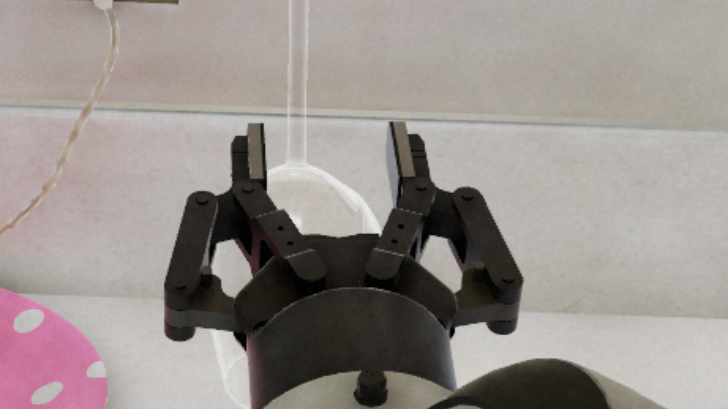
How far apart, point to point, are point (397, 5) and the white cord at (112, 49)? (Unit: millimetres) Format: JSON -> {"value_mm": 135}
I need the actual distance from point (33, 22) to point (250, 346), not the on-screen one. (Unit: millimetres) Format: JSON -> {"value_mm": 294}
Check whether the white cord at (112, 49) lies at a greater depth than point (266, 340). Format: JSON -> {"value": true}
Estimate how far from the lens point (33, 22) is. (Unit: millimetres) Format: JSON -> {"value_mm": 1021}
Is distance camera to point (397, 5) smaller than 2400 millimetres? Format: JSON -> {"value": true}
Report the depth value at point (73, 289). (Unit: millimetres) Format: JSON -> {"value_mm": 1080}
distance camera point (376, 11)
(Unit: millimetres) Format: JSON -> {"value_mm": 1015}
